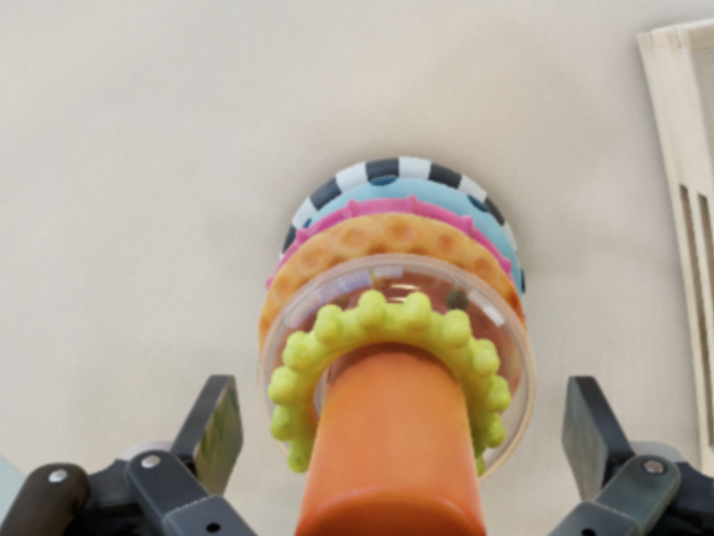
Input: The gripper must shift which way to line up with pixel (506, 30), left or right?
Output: In this image, pixel (506, 30) sits on the gripper's right.
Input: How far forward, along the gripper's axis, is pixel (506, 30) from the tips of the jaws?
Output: The forward distance from the fingertips along the approach axis to pixel (506, 30) is 13.0 centimeters.
